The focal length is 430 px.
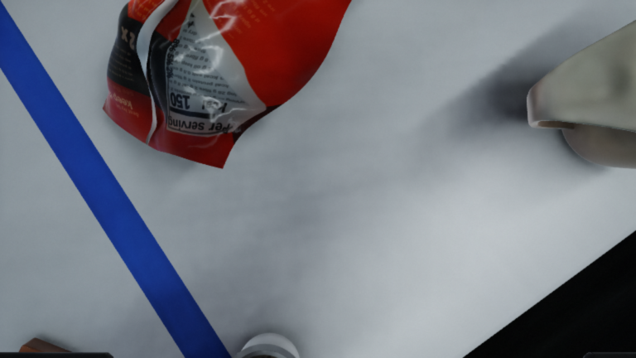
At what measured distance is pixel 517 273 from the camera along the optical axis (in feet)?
0.867

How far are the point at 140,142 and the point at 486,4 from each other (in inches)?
9.46

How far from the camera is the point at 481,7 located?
0.280 meters

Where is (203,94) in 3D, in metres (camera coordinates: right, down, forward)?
(-0.054, -0.040, 0.205)

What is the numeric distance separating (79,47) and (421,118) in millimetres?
227

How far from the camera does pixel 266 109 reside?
8.58 inches

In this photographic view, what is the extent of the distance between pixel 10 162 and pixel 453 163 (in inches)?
11.08

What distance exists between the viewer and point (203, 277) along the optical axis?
0.267m

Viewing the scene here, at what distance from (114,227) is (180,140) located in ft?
0.317

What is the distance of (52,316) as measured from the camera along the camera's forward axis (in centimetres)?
26.6

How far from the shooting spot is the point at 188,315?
265 mm

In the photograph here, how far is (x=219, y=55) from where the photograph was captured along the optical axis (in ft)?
0.659

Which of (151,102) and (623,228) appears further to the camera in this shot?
(623,228)

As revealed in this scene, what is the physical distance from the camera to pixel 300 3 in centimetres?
21.2

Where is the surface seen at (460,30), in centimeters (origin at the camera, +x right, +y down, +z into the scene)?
(9.2, -9.6, 27.9)

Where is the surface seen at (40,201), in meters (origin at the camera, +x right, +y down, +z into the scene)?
(-0.175, 0.014, 0.272)

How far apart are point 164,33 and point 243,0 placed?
0.040 meters

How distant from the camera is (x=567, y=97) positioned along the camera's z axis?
191 millimetres

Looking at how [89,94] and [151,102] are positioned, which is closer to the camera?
[151,102]

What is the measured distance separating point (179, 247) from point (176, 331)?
0.168 feet

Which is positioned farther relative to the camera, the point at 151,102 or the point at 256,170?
the point at 256,170
